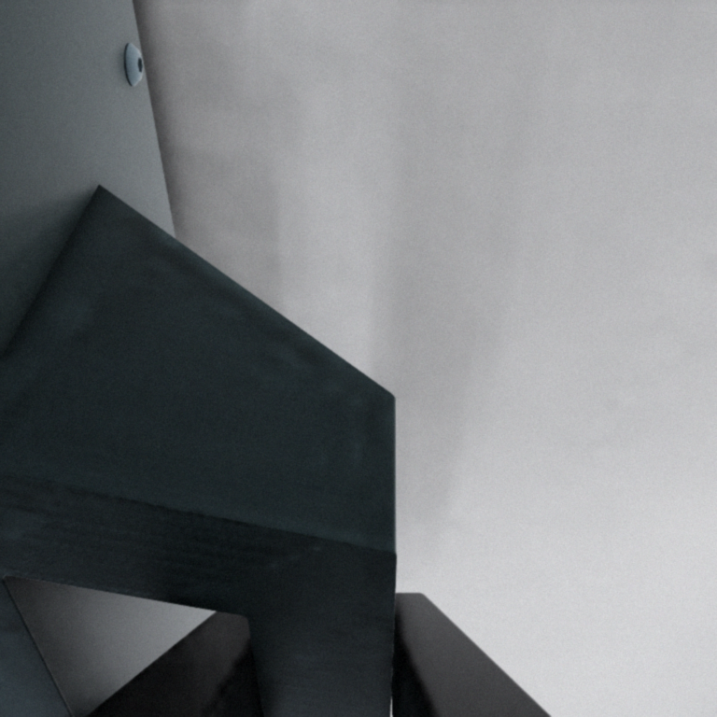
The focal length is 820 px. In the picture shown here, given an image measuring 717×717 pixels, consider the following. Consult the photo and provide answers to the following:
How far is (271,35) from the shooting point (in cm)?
12.8

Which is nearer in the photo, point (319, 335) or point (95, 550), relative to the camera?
point (95, 550)

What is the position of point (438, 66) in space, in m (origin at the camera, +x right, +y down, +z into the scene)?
(0.013, -0.046, 0.131)

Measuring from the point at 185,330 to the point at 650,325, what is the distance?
0.357ft

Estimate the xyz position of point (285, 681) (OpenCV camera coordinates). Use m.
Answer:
(-0.008, 0.035, 0.088)

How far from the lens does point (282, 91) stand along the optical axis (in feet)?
0.440

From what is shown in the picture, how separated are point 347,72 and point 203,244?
43 millimetres

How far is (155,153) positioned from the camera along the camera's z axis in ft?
0.413

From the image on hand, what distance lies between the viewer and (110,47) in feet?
0.344

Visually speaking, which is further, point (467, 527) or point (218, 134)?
point (467, 527)

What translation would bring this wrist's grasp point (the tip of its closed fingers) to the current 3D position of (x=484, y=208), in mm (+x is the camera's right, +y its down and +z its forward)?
(25, -59, 43)

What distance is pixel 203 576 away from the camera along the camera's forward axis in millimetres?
75

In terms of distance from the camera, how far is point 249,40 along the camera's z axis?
12.9cm

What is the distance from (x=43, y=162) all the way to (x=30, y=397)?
0.026m

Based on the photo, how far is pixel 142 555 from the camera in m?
0.073

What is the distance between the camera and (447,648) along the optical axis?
8.4cm

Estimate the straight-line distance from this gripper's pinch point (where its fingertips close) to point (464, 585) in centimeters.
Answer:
12.9

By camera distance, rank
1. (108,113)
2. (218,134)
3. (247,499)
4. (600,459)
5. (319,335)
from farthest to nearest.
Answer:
1. (600,459)
2. (319,335)
3. (218,134)
4. (108,113)
5. (247,499)

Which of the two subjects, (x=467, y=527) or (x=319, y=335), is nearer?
(x=319, y=335)

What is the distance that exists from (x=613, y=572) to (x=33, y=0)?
0.193 meters

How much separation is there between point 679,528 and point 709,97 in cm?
11.4

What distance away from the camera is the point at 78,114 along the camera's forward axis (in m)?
0.094

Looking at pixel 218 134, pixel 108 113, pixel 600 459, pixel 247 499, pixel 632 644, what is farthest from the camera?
pixel 632 644

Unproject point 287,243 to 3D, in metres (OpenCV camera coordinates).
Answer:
(-0.013, -0.022, 0.153)

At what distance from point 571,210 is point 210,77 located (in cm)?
6.6

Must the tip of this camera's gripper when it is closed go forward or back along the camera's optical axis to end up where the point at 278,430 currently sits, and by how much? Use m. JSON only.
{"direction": "back", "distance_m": 0.025}

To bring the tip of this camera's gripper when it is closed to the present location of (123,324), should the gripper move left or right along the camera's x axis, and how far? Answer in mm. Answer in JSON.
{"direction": "left", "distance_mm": 22}
